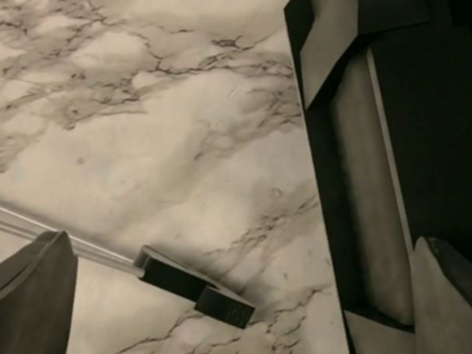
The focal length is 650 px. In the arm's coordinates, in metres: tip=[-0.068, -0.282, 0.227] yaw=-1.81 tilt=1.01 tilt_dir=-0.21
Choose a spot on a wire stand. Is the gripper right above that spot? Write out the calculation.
Wire stand: at (179, 281)
Spot straight below the gripper: (289, 233)
Offset right in the image ≈ -0.055 m
Offset up in the image ≈ -0.026 m
Image right, in the arm's axes = (cos(yaw), sin(yaw)) = (cos(-1.81), sin(-1.81)) = (-0.237, -0.972)
Image up, in the arm's axes = (-sin(yaw), cos(yaw)) = (0.972, -0.237)
Move = offset right × image right + offset up × image up = -0.055 × (-0.237, -0.972) + (-0.026) × (0.972, -0.237) = (-0.012, 0.060) m
New position = tip + move = (-0.068, -0.282) + (-0.012, 0.060) = (-0.080, -0.222) m
Length of the move = √((-0.012)² + 0.060²) = 0.061 m
Lined up (within 0.02 m)? 0.061 ≥ 0.02, so no
